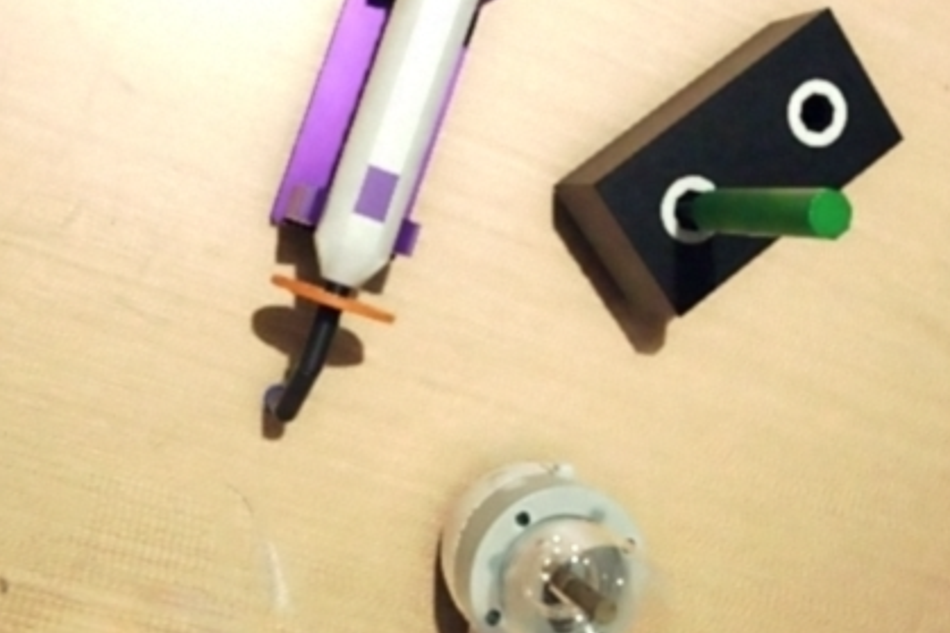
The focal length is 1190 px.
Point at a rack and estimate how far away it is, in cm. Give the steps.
Position in the image: (781, 94)
Endpoints: (603, 261), (863, 66)
Size in the image = √((863 - 603)² + (261 - 66)²) = 325 px
True size ≈ 10.2 cm
Depth = focal length · true size / size in the image = 1190 · 10.2 / 325 = 37.3 cm
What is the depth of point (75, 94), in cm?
34.1
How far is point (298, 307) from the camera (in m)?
0.366
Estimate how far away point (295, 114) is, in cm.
36.0
